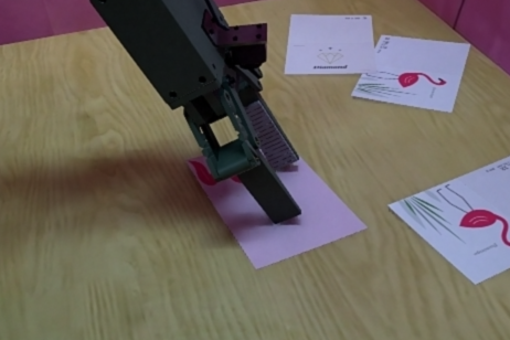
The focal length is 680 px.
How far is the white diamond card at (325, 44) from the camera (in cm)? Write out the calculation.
True span ≈ 9.4 cm
Edges: (288, 44), (373, 44)
Apparent span = 373 - 288 = 85 px
Depth = focal length · true span / apparent span = 680 · 9.4 / 85 = 75.2 cm
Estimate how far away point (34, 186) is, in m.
0.599
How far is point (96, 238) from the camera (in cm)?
53.8
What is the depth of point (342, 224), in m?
0.524
